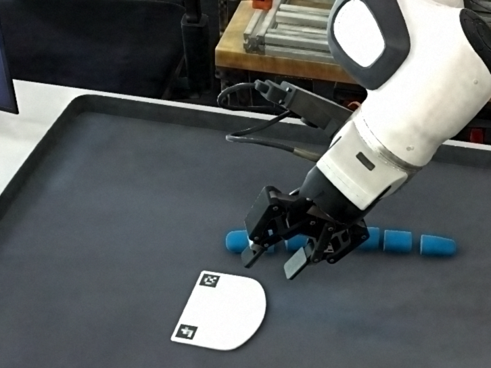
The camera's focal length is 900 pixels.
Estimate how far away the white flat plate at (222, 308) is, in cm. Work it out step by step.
Real span ≈ 9.4 cm
Opposite edges: (186, 304), (263, 319)
Apparent span = √((263 − 186)² + (319 − 304)²) = 78 px
Depth = focal length × real span ÷ apparent span = 900 × 9.4 ÷ 78 = 108.5 cm
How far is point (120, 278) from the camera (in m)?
1.093
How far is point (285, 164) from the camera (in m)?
1.269
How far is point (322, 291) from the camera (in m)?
1.083
